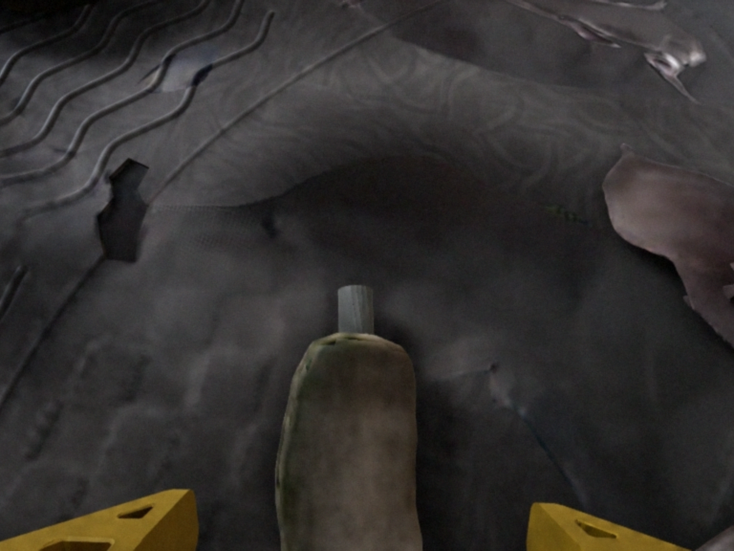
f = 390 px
How much higher or lower than the tool line is point (572, 253), as seen by the wrist camera? Tell me briefly.
Answer:
Around 4.3 cm up, I think.
In the end effector's frame, where vertically is point (239, 548) compared with the gripper's line of pointing? Tell me briefly.
Answer:
3.1 cm down relative to the gripper axis.
Estimate the vertical offset, in the gripper frame, from the end-effector axis to the rounded oblong container. Tell me briefly.
Answer:
Looks like 1.3 cm up.
How much farther forward along the gripper's axis is point (591, 253) than the fingertips? Tell me briefly.
Answer:
I'd say 6.9 cm.
What's the remaining forward stroke to the rounded oblong container? Tell me briefly.
Answer:
The rounded oblong container is 2.1 cm ahead.
Report the distance point (572, 253) lies ahead of the fingertips along the gripper's heading. Tell me briefly.
Answer:
That'd be 6.9 cm.
Point (239, 548) — how far ahead of the fingertips along the approach axis? Tell me briefly.
Answer:
Roughly 1.5 cm ahead of the tips.
